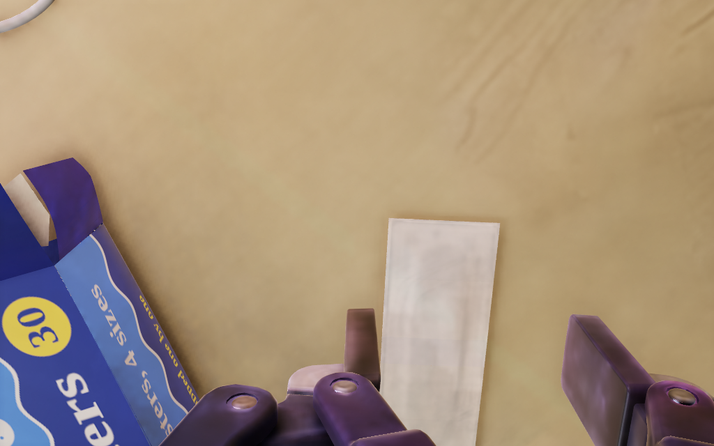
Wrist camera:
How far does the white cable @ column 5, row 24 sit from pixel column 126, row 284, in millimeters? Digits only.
83
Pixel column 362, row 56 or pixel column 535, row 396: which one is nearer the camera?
pixel column 362, row 56
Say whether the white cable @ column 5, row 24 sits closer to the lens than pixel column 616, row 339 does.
no
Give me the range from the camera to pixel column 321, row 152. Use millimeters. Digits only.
197
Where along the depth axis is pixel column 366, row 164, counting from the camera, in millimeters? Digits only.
198
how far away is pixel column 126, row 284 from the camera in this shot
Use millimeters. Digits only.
196
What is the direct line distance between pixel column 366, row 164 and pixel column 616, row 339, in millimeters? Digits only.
89
